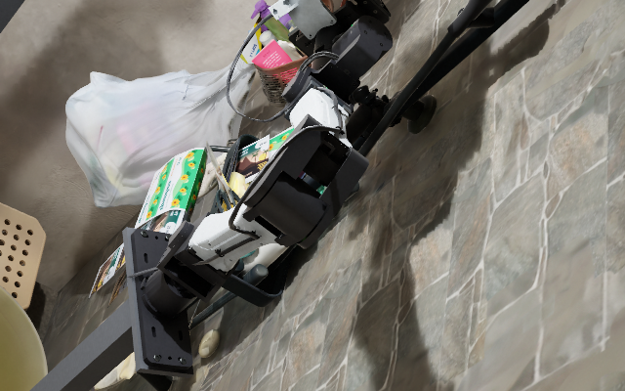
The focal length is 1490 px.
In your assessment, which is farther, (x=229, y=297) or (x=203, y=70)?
(x=203, y=70)

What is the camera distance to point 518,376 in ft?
5.50

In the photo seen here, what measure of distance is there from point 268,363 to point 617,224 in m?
0.82

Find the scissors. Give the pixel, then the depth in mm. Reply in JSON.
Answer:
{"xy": [211, 155], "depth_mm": 2468}

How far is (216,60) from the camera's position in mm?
2981

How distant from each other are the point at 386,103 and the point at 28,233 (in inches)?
54.42

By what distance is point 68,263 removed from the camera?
11.754ft

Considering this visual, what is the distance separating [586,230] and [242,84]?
1.16m

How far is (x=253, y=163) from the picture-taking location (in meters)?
2.50

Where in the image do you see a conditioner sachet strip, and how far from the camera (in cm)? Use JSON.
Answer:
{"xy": [114, 262], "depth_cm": 253.4}

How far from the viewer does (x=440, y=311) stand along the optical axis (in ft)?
6.27

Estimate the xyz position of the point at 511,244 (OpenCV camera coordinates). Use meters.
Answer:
(0.244, 0.061, 1.835)

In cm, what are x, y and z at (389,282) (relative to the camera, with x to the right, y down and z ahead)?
(10.7, 12.1, 208.2)

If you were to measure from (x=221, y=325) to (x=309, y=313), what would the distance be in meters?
0.35

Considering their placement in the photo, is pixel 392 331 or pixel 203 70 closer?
pixel 392 331

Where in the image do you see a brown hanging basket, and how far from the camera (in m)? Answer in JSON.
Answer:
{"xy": [285, 68], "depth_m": 2.612}

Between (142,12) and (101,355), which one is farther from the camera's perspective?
(142,12)

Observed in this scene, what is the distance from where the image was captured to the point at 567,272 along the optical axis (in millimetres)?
1692

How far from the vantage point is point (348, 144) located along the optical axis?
1.74 m

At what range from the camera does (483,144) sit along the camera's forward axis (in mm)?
2028
